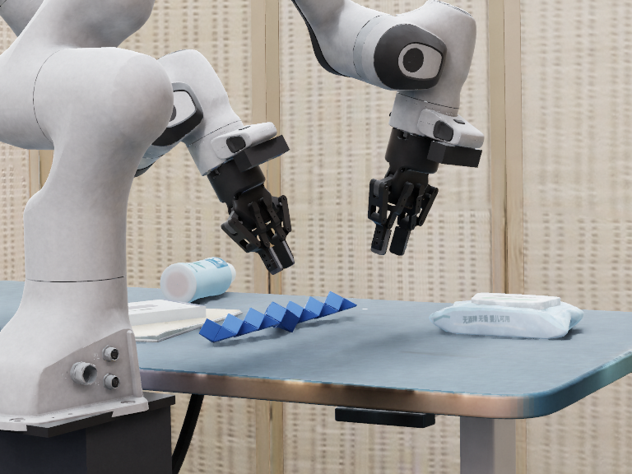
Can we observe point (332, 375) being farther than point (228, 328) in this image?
No

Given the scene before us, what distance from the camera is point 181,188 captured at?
10.743ft

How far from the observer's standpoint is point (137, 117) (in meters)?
1.725

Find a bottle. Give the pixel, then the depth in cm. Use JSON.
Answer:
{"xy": [182, 287], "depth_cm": 265.5}

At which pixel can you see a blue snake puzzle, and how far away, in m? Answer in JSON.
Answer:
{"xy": [241, 327], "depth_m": 2.277}

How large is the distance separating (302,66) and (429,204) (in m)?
0.869

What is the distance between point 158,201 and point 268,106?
0.992ft

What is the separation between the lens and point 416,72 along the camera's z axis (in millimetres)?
2189

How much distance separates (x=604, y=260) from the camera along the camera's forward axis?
9.536 feet

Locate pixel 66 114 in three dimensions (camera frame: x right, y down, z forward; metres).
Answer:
(-0.260, -0.127, 1.744)

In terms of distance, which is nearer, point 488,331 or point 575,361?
point 575,361

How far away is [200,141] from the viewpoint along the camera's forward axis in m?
2.404

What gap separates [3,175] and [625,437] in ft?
4.256

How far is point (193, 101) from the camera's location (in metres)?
2.376

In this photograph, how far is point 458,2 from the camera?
2973 mm

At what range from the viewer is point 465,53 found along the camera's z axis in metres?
2.243

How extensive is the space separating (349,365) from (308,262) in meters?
1.111

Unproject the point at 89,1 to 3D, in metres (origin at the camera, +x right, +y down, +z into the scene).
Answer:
(-0.244, -0.254, 1.802)

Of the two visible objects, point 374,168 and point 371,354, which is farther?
point 374,168

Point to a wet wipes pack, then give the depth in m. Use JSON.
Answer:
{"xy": [545, 321], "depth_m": 2.255}
